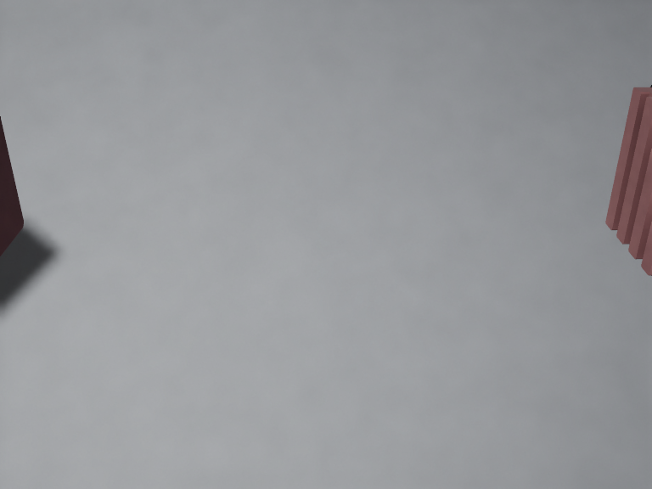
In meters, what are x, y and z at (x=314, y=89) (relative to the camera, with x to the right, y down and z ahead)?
(-0.016, -0.215, 0.989)

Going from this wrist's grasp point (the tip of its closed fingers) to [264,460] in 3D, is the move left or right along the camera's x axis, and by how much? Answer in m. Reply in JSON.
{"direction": "left", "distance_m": 0.070}

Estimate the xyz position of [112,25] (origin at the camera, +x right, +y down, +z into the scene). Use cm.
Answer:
(-30.6, -31.3, 102.2)

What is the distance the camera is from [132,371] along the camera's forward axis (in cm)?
85.8

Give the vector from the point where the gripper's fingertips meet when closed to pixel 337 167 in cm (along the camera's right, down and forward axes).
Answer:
(1.7, -8.4, 84.2)

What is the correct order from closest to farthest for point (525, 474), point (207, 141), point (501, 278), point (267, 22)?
point (525, 474) → point (501, 278) → point (207, 141) → point (267, 22)

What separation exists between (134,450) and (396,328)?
34.0cm

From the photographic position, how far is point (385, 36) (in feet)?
3.34

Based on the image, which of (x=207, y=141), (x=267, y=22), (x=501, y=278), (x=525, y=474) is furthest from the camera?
(x=267, y=22)

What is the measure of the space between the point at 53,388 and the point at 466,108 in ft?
2.12

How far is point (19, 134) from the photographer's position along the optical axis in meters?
0.96

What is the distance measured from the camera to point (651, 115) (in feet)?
0.28

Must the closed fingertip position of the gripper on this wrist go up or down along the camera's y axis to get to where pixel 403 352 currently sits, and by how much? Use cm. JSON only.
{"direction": "down", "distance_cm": 15.0}

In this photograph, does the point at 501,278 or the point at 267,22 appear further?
the point at 267,22

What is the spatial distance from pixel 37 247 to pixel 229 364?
29.2 cm

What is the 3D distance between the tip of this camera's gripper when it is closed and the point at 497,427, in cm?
79.4

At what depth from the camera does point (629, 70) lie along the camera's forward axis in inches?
39.46

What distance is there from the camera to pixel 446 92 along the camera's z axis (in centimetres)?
98.9

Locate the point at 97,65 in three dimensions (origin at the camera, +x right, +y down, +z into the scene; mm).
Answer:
(-321, -251, 999)

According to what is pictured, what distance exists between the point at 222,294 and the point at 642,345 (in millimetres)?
521

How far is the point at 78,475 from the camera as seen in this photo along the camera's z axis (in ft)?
2.68

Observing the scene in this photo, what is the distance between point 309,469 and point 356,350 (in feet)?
0.49

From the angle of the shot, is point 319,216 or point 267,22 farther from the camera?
point 267,22

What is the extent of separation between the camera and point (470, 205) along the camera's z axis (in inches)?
36.69

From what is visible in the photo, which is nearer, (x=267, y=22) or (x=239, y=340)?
(x=239, y=340)

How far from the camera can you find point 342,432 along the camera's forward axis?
83.5 cm

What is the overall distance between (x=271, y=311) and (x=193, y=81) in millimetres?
349
